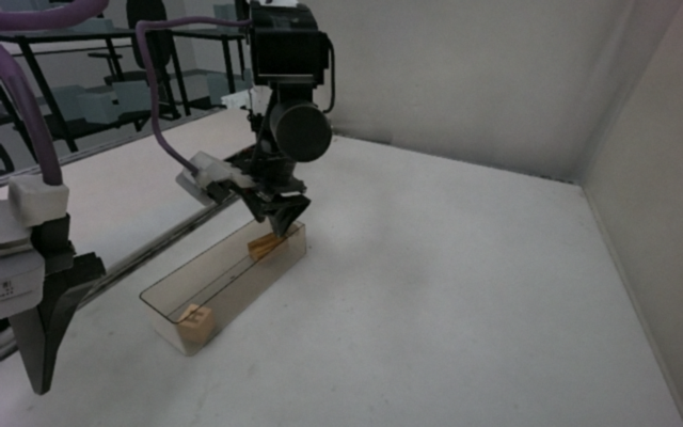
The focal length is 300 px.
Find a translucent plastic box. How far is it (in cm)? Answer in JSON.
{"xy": [212, 277], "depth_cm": 44.6}
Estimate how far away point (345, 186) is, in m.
0.713
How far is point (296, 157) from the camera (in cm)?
30.8
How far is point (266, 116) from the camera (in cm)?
36.5
